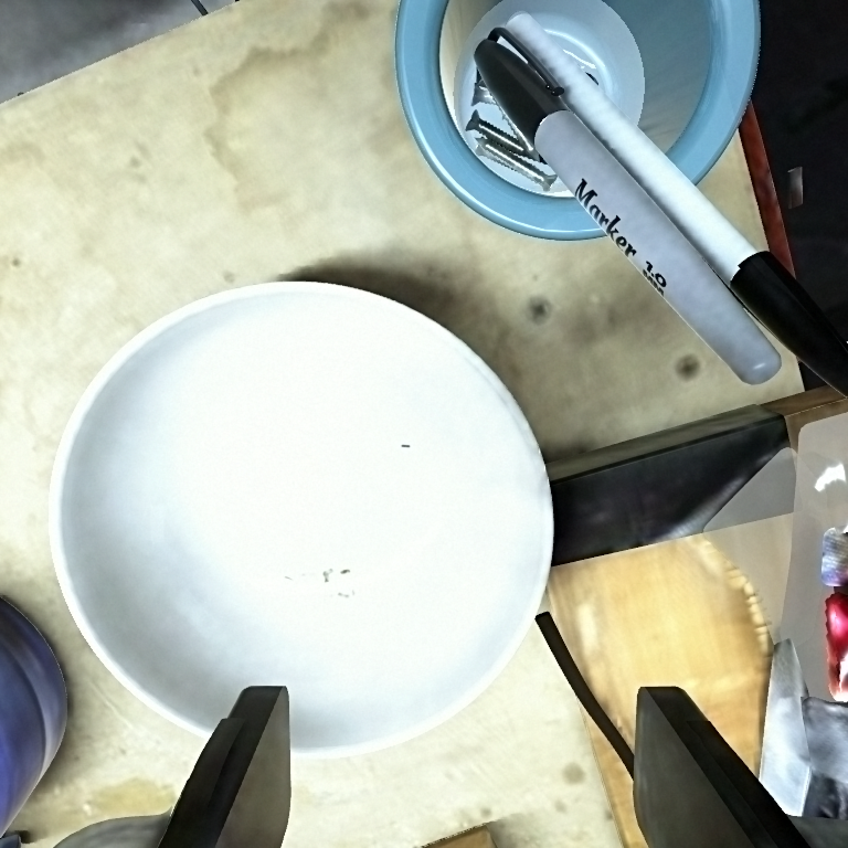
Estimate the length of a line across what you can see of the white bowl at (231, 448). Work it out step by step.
Real size: about 14.3 cm
Edges: (54, 462), (548, 573)
Size in pixels = sqrt((548 - 54)^2 + (573 - 462)^2) = 506 px
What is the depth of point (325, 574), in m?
0.238
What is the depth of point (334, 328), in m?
0.203
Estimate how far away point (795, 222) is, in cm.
112.8
